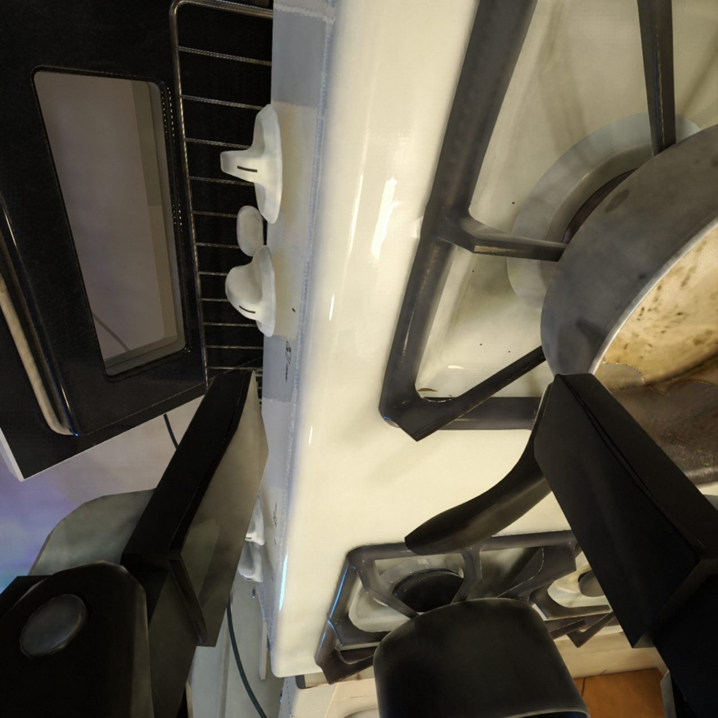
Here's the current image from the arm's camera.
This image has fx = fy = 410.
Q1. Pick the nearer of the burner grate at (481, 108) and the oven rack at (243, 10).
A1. burner grate

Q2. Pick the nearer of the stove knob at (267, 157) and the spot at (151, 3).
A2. stove knob at (267, 157)

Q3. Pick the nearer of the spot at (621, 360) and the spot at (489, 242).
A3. spot at (489, 242)

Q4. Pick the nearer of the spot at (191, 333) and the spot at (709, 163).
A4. spot at (709, 163)

